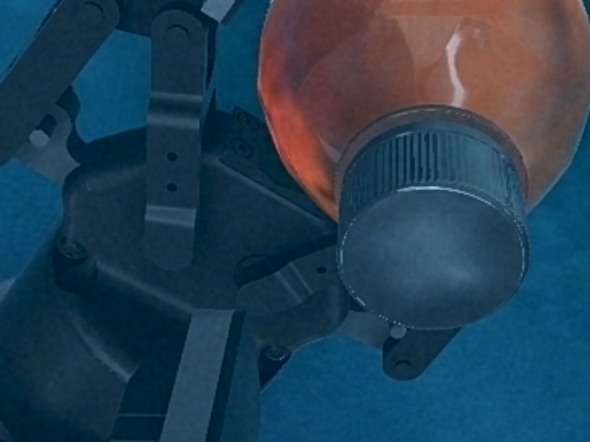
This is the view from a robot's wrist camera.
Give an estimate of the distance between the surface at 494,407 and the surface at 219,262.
about 0.213 m

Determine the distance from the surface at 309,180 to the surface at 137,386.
about 0.069 m

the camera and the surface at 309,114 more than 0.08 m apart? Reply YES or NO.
YES

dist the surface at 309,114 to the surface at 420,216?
about 0.036 m

